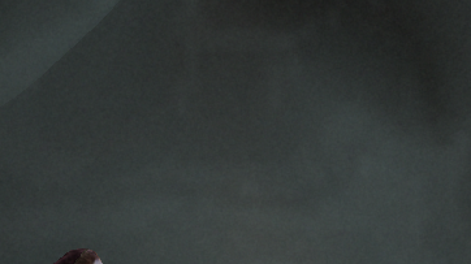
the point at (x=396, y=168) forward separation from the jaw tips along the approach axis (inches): 0.7
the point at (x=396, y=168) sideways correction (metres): right: 0.017
